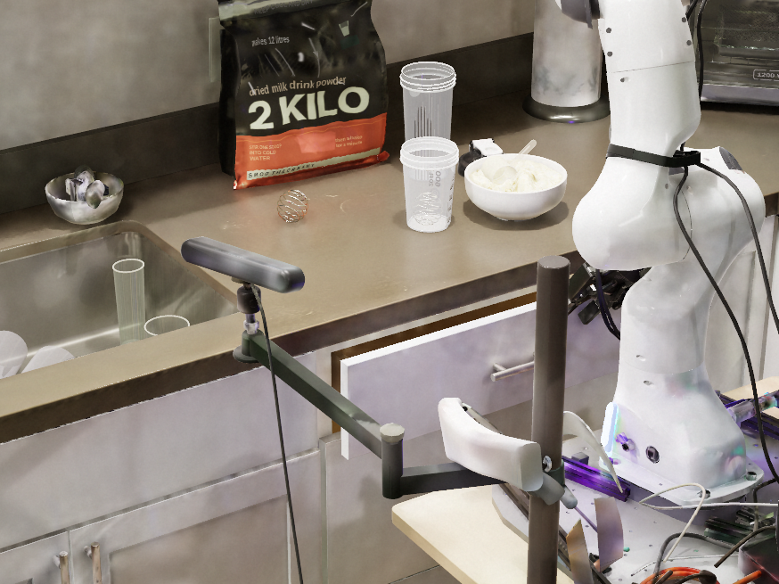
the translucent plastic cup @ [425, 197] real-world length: 15 cm
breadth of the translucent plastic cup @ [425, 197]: 8 cm
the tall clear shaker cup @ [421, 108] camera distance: 327 cm
